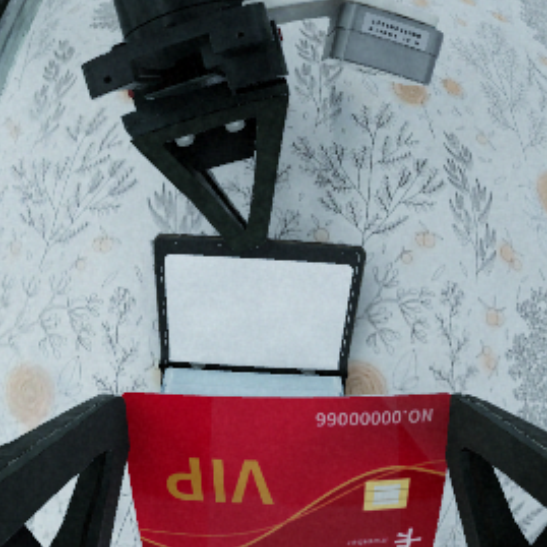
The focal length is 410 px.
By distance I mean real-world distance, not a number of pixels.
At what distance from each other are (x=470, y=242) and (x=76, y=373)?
26.5cm

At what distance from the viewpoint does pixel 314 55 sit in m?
0.274

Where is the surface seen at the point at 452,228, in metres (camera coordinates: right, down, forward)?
(0.117, -0.031, 0.249)

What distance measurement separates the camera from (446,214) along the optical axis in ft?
0.822

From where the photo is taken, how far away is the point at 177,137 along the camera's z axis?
0.151m

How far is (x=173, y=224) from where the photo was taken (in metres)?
0.243

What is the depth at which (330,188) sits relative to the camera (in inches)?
9.89

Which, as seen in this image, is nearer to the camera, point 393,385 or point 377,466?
point 377,466

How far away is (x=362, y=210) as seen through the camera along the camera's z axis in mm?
249

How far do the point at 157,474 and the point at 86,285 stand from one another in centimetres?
16.9

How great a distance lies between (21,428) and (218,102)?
226 millimetres

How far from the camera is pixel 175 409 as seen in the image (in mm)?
94

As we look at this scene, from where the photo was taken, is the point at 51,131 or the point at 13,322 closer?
the point at 13,322

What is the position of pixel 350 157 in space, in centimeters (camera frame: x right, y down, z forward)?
(5.0, -7.7, 25.6)

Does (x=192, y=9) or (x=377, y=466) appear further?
(x=192, y=9)

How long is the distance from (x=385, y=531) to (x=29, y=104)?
1.137 feet

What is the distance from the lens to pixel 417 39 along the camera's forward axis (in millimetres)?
127
